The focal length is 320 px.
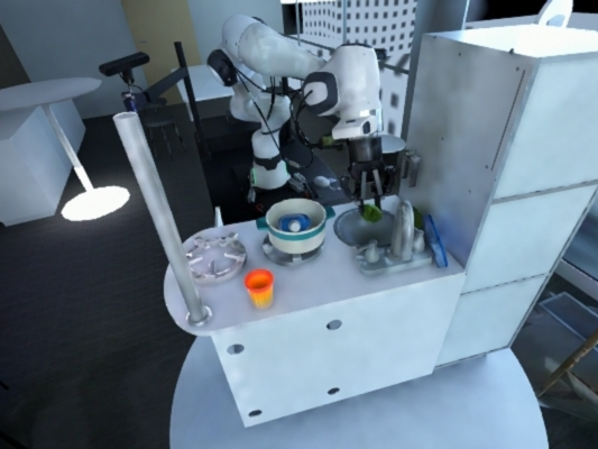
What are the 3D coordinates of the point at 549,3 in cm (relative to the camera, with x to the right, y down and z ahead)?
(51.9, -45.7, 65.8)

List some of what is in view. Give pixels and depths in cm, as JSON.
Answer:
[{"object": "orange cup", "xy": [263, 290], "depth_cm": 54.4}, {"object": "white pot", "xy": [283, 239], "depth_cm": 63.0}, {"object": "white cabinet", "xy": [543, 107], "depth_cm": 45.9}, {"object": "blue sponge", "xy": [437, 245], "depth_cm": 60.3}]

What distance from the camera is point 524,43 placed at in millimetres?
493

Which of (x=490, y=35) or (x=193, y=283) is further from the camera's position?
(x=490, y=35)

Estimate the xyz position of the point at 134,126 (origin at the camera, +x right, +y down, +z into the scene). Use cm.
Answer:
(-18.4, -10.9, 36.5)

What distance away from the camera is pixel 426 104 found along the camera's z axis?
0.654 m

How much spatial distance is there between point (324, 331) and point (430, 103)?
1.638ft

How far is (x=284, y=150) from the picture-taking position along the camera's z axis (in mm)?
1836

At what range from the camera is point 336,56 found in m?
0.642

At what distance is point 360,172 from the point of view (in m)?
0.701

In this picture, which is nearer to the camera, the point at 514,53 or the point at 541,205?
the point at 514,53

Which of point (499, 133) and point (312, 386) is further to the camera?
point (312, 386)

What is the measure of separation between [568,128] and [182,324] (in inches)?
27.71

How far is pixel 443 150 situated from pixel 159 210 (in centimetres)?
52.2

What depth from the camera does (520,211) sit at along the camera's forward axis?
0.578 m

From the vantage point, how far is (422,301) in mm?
649

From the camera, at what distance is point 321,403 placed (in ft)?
2.632

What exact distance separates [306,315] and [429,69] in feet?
1.738
